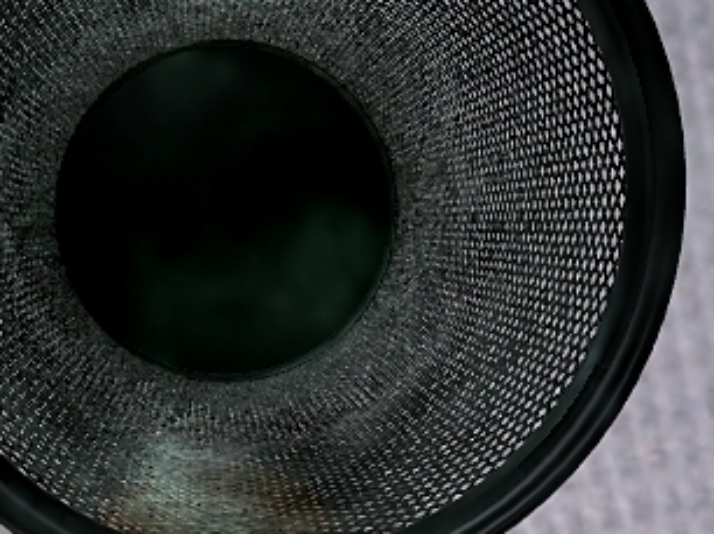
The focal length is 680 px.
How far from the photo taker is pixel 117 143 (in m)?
0.150

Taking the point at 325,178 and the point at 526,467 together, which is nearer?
the point at 526,467

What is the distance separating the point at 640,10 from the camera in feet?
0.237

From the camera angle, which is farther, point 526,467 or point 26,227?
point 26,227

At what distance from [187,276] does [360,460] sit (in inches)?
2.86

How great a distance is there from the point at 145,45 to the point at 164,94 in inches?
0.60

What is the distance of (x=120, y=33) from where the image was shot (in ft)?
0.401

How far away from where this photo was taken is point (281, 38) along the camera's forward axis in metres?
0.146

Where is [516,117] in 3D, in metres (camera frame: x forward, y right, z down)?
(0.101, 0.021, -0.021)

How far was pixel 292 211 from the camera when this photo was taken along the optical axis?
15.8 centimetres

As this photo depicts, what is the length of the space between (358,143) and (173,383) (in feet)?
0.225

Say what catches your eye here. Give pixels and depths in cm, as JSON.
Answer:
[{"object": "black mesh pen holder", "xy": [253, 157], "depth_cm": 15.6}]

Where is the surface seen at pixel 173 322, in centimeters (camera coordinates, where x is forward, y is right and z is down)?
(15.4, -4.3, 1.3)

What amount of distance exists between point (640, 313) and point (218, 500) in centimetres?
5.6

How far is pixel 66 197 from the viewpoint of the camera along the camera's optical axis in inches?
5.83

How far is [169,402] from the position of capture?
0.129 m

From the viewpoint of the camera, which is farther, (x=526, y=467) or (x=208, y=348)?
(x=208, y=348)

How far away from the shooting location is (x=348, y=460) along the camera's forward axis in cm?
10.0
